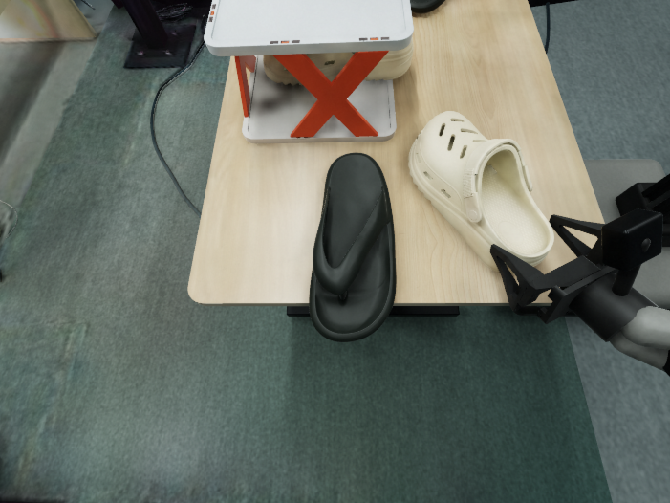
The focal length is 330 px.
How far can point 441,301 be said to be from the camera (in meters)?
0.446

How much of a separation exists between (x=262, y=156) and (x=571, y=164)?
49.4cm

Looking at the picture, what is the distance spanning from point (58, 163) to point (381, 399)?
1552mm

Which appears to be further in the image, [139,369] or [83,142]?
[83,142]

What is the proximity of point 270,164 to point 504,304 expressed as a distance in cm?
41.0

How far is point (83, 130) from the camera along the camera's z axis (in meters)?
1.419

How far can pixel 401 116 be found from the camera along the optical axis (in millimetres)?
573

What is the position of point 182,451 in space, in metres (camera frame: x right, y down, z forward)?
(-0.434, 0.569, 0.941)

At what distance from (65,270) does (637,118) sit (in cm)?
225.6

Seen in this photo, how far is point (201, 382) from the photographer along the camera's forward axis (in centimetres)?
101.0

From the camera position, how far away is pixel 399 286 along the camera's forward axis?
0.457 metres

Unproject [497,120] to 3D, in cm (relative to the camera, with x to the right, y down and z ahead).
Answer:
(27.5, -22.1, 56.0)

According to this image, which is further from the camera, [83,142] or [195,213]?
[83,142]

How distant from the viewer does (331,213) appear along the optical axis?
1.564 feet

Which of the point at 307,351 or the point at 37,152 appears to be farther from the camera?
the point at 37,152

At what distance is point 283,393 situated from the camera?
0.989 meters

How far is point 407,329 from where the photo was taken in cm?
104.6

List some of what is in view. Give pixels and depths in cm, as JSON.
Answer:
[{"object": "black flip flop", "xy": [365, 231], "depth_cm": 43.5}, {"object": "shoe rack", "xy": [342, 0], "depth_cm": 43.1}, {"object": "cream clog", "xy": [496, 218], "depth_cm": 46.0}]
